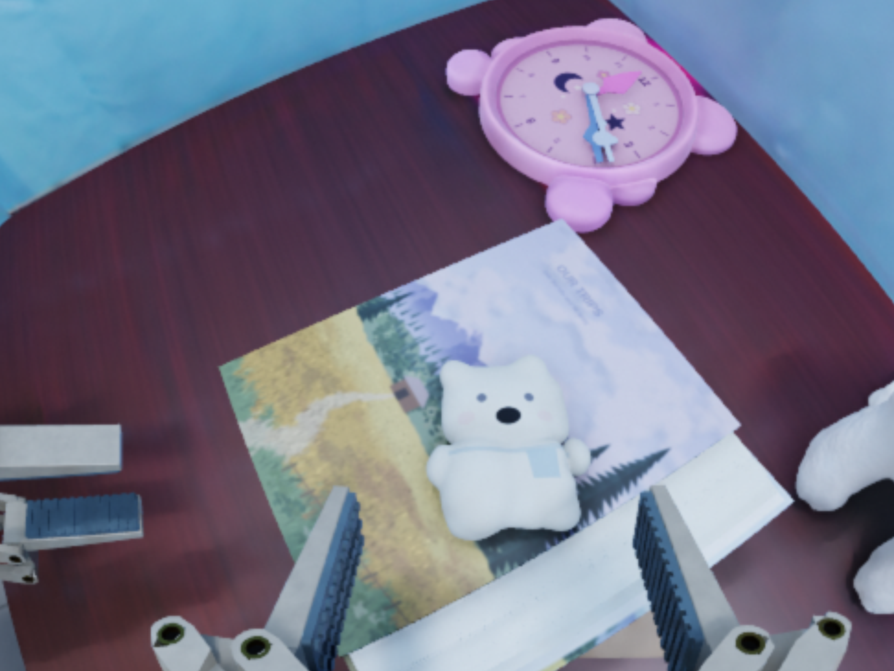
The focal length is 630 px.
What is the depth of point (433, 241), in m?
0.413
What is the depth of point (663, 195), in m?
0.429
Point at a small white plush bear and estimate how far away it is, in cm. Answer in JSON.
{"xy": [504, 432], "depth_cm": 22.9}
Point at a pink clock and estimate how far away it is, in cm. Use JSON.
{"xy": [573, 120], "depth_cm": 45.0}
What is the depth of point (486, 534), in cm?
21.3
